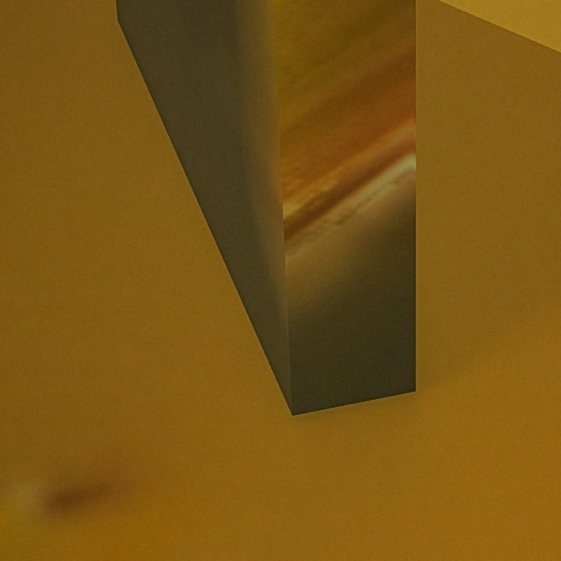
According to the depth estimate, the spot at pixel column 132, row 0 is 29 inches from the camera.
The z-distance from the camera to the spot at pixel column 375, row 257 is 25 inches.
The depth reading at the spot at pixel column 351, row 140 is 24 inches.
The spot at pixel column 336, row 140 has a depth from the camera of 24 inches.
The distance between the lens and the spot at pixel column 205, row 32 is 26 inches.
